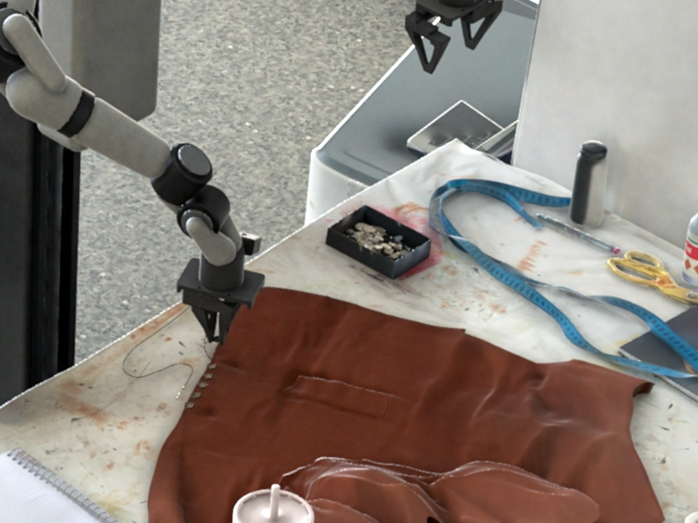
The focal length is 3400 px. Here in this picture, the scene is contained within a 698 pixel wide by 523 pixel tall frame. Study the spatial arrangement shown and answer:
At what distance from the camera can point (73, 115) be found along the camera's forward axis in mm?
4222

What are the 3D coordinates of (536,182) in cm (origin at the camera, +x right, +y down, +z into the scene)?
(26.7, -11.3, 485.8)

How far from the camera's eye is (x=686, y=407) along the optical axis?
4448mm

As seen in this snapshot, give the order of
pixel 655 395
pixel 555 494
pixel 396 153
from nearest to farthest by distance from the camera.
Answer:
pixel 555 494, pixel 655 395, pixel 396 153

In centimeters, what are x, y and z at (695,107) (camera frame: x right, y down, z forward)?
(47.1, -20.9, 462.5)

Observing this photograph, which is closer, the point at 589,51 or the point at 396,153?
the point at 589,51

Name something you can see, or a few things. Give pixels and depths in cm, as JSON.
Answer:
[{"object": "gold scissors", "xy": [669, 290], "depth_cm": 464.6}, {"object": "black cylindrical container", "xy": [583, 213], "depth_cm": 475.7}, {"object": "blue tape measure", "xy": [497, 191], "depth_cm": 481.6}]

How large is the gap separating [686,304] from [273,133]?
189.8cm

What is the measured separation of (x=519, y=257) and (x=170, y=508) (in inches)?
29.92

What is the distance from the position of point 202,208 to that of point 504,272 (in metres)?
0.535

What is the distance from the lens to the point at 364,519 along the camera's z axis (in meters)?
4.071

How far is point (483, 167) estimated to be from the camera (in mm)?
4880

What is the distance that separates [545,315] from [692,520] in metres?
0.464

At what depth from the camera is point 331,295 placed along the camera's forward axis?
15.078 feet

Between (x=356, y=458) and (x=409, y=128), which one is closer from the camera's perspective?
(x=356, y=458)

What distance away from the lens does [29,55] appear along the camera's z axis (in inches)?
164.95

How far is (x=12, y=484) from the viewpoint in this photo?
418.2 cm

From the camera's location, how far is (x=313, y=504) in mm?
4126
